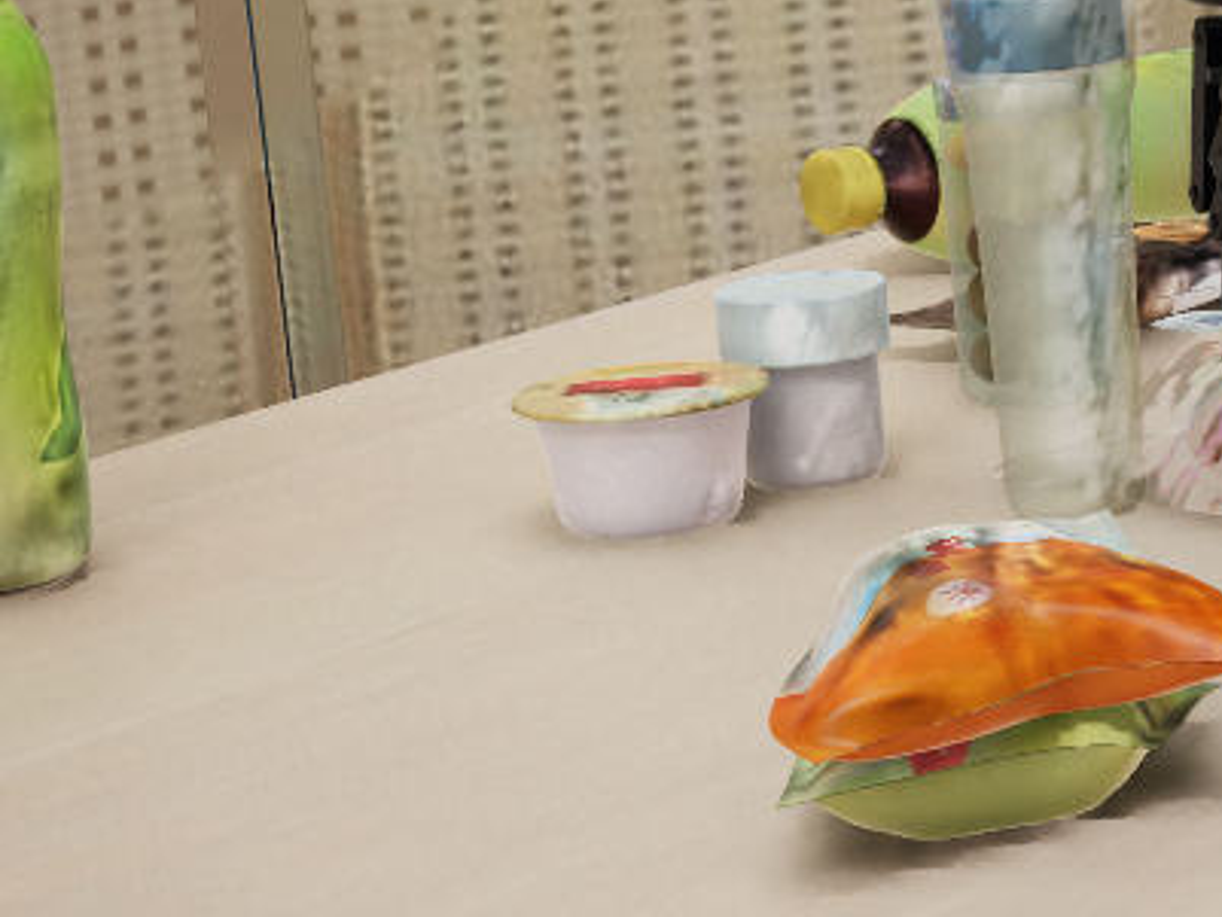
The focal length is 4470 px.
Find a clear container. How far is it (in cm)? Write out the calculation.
Location: (1028, 205)
Edges: (984, 304), (1136, 291)
Apparent span = sqrt((1136 - 984)^2 + (304 - 291)^2) = 153 px
Physical span: about 4.3 cm
Distance from the camera = focal length * physical span / apparent span = 4470 * 4.3 / 153 = 125.6 cm
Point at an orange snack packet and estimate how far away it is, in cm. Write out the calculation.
Location: (1001, 635)
Edges: (792, 671), (1194, 576)
Apparent span = sqrt((1194 - 792)^2 + (671 - 576)^2) = 413 px
Physical span: about 9.1 cm
Distance from the camera = focal length * physical span / apparent span = 4470 * 9.1 / 413 = 98.5 cm
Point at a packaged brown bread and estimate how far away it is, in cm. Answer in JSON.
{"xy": [1202, 418], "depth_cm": 124.3}
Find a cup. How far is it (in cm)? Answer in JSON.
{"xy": [592, 434], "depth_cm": 126.1}
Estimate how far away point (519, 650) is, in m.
1.154
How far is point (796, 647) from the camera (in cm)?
113.3
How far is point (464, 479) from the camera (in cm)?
137.1
